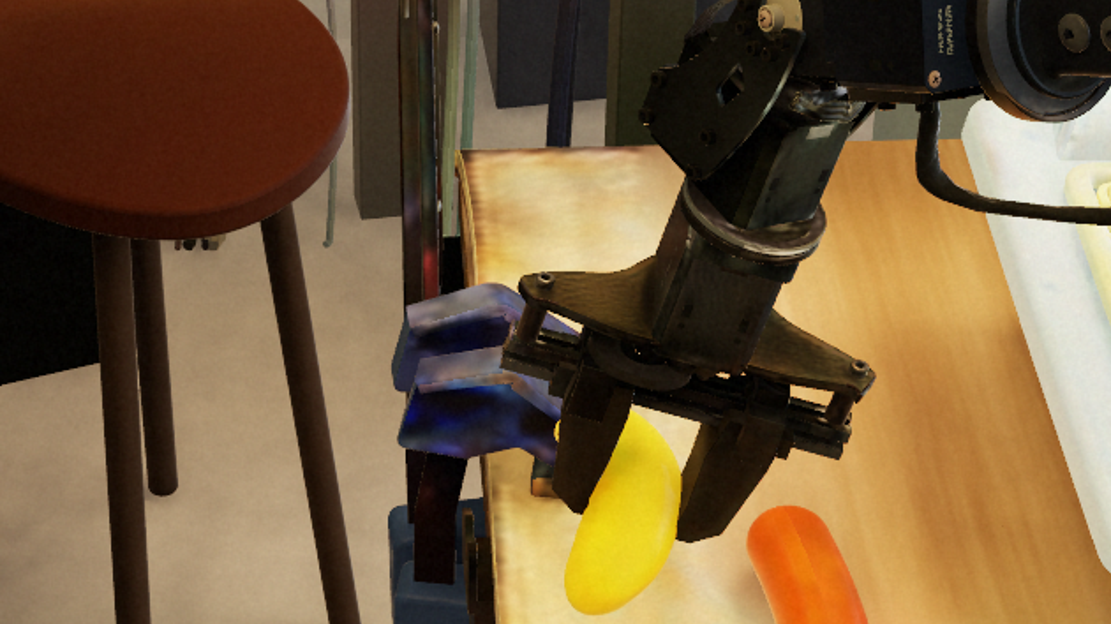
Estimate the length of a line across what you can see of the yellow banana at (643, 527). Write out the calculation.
Physical span: about 2.6 cm
Edges: (589, 503), (673, 541)
Span in pixels = sqrt((673 - 589)^2 + (541 - 503)^2) = 92 px
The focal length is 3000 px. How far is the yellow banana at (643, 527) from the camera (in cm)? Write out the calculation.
Depth = focal length * physical span / span in pixels = 3000 * 2.6 / 92 = 84.8 cm
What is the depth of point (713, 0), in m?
2.646
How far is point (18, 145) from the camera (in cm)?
170.8
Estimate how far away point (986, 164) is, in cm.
100.5
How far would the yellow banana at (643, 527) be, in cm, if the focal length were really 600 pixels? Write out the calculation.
Depth = focal length * physical span / span in pixels = 600 * 2.6 / 92 = 17.0 cm
